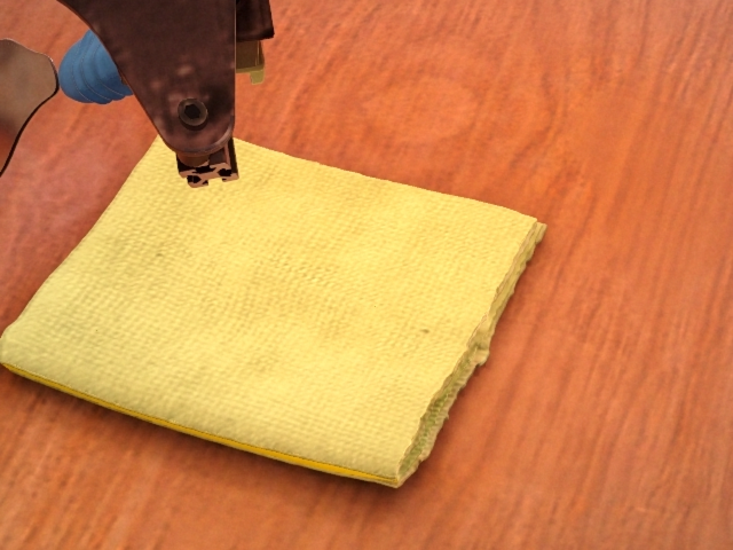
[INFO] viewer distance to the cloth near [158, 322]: 21.6 inches
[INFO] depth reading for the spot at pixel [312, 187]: 23.1 inches
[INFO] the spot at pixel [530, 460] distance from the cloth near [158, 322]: 3.9 inches
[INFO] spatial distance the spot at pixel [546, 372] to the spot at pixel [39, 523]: 5.2 inches
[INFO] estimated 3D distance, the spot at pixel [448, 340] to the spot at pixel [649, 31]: 6.0 inches
